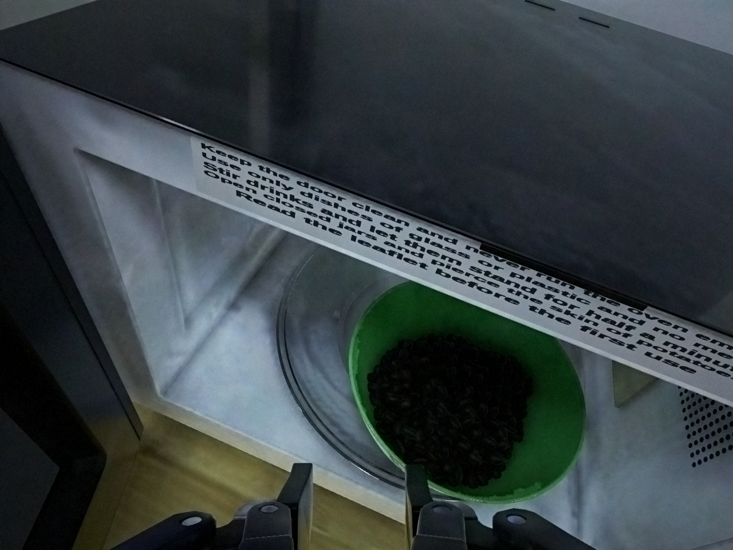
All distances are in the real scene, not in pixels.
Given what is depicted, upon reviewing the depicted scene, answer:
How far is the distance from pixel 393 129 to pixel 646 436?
25.7 cm

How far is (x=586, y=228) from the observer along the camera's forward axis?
0.458 feet

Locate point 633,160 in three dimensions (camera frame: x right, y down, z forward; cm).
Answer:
(10.8, -4.6, 17.7)

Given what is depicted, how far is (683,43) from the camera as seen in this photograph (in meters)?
0.32

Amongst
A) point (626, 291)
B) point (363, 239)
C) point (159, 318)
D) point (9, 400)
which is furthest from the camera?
point (159, 318)

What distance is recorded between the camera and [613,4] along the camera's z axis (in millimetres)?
410

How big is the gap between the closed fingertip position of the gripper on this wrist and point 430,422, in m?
0.14

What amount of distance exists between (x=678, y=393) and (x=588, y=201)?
18.6 cm

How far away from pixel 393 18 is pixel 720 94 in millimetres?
195

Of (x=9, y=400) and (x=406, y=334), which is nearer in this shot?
(x=9, y=400)

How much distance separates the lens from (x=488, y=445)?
0.955 ft

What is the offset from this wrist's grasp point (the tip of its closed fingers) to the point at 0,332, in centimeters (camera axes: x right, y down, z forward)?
(-13.5, -6.0, 0.1)

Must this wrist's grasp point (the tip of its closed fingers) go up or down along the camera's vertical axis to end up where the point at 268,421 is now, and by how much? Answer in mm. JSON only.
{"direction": "down", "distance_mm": 24}

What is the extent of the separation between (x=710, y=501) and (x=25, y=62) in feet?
1.10

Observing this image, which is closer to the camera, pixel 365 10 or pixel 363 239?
pixel 363 239

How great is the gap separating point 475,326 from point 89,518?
28.3 centimetres

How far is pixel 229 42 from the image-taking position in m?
0.18

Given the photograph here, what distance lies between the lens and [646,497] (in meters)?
0.25

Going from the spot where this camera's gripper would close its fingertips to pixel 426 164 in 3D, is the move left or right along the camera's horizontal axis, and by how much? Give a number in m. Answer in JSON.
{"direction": "right", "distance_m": 0.023}

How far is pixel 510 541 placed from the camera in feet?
0.35

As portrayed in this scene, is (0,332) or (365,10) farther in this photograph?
(365,10)

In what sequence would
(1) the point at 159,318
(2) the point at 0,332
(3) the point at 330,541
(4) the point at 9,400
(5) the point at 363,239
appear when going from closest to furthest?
(5) the point at 363,239, (2) the point at 0,332, (4) the point at 9,400, (1) the point at 159,318, (3) the point at 330,541

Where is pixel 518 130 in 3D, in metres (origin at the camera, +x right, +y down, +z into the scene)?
(0.061, -0.058, 0.177)

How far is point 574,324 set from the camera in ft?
0.45

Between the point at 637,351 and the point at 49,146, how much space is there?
0.722ft

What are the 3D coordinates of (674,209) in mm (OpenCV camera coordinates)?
(111, -24, 158)

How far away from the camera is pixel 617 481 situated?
0.28m
